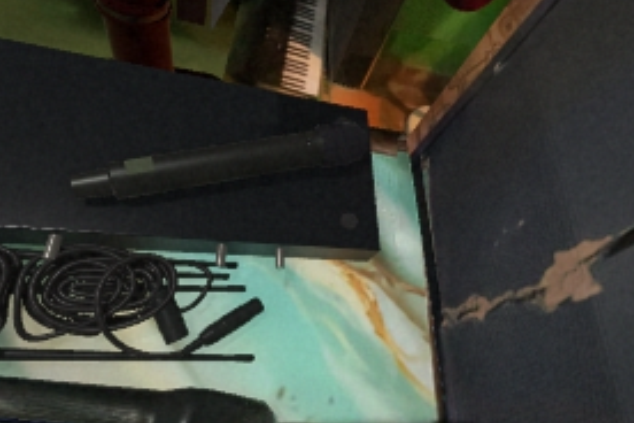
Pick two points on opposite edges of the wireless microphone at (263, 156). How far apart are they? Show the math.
Physical size: about 30.6 cm
Opposite edges: (72, 188), (367, 139)
Size in pixels = sqrt((367 - 72)^2 + (188 - 139)^2) = 299 px
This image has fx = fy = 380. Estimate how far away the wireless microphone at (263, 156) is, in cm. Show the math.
Distance from the camera = focal length * physical size / size in pixels = 380 * 30.6 / 299 = 38.9 cm
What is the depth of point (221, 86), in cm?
49.5
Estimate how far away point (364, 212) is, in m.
0.488
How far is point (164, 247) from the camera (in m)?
0.414
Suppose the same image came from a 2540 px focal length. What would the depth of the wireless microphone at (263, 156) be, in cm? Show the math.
Distance from the camera = focal length * physical size / size in pixels = 2540 * 30.6 / 299 = 259.9 cm
